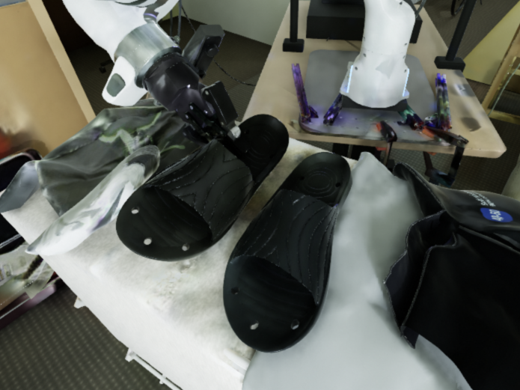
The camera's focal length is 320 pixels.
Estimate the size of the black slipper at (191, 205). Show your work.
Real span ≈ 28.0 cm
Edge pixels: (128, 248), (288, 140)
Span in the image = √((288 - 128)² + (248 - 140)²) = 193 px
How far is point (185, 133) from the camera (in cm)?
52.2
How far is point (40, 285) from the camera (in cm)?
134.2
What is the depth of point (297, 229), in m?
0.334
